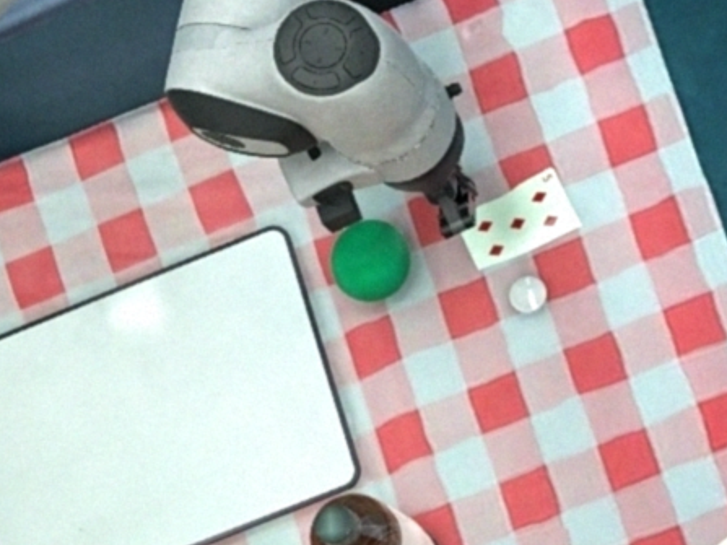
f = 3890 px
> Distance of the playing card near [527, 204] from the lens, in feet? Number only.
9.8
> How far back from the lens is the white board near [173, 466], in feet? Number only.
10.0
> How far into the scene is the green ball near [370, 262], counting from the camera, in feet? Number only.
9.7
> What is the distance between the camera and pixel [719, 168], in feet? Number only.
9.7
